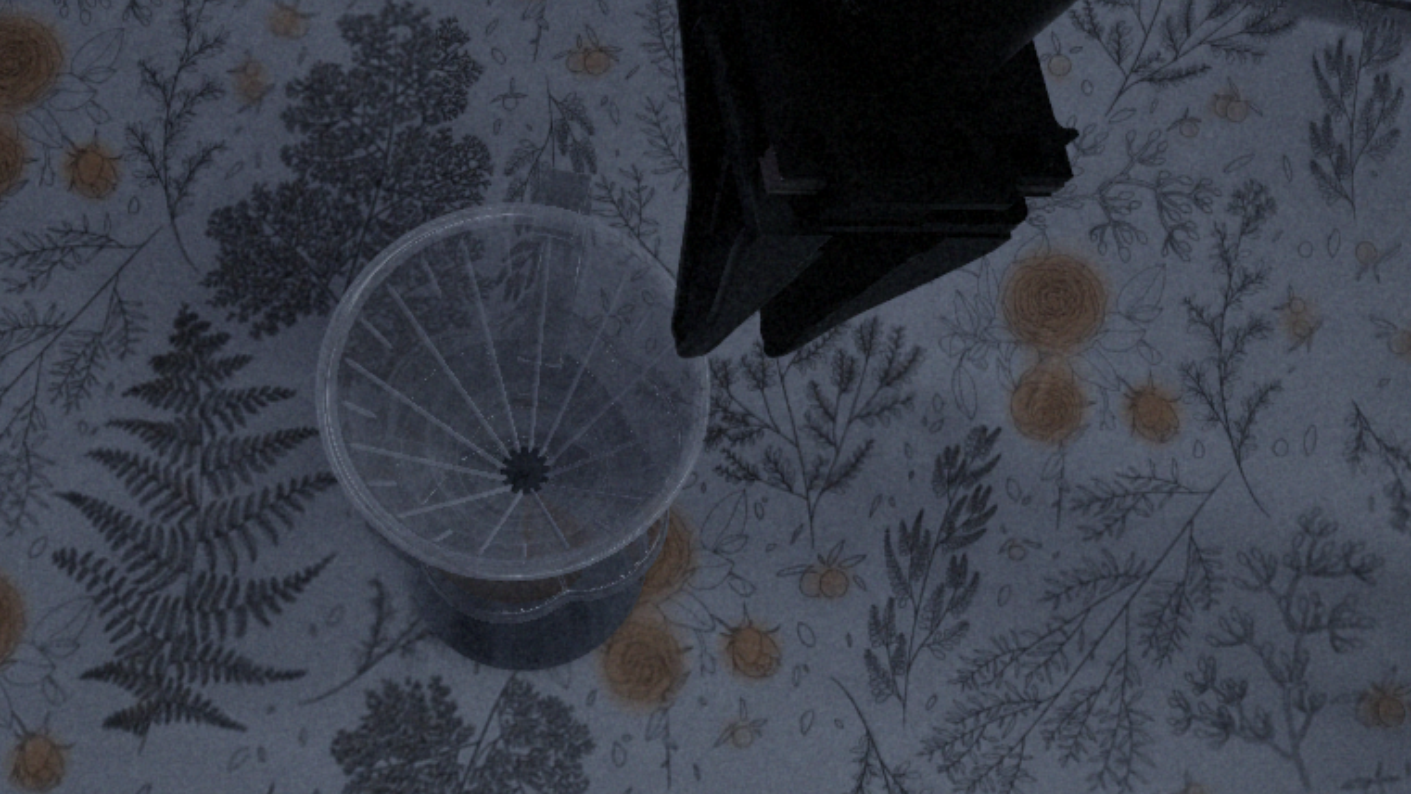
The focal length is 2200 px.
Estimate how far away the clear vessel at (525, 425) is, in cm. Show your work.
Physical span ~ 12.4 cm
Opposite edges: (434, 219), (601, 597)
Span in the image = sqrt((601 - 434)**2 + (597 - 219)**2) = 413 px
Distance from the camera = focal length * physical span / span in the image = 2200 * 12.4 / 413 = 66.1 cm
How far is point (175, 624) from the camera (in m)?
0.79
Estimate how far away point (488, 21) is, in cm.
85.3
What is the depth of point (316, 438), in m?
0.81
